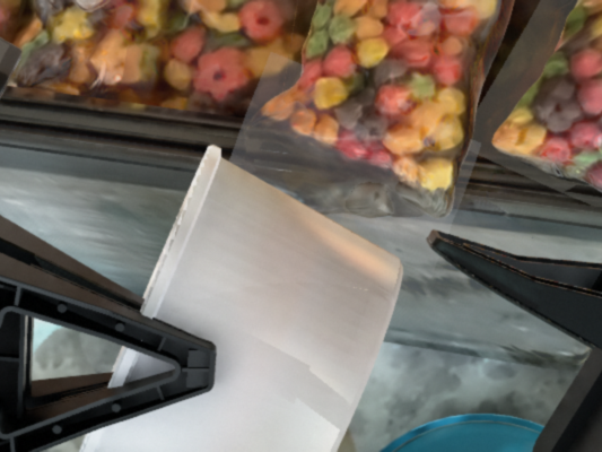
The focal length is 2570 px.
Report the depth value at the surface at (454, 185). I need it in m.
about 1.014 m
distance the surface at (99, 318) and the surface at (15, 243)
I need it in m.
about 0.035 m
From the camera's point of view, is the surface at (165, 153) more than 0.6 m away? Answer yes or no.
yes
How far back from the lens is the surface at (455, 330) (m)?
about 1.195 m
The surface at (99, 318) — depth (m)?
about 0.765 m
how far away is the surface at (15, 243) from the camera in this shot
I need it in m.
about 0.771 m
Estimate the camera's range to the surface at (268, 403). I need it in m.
about 0.777 m
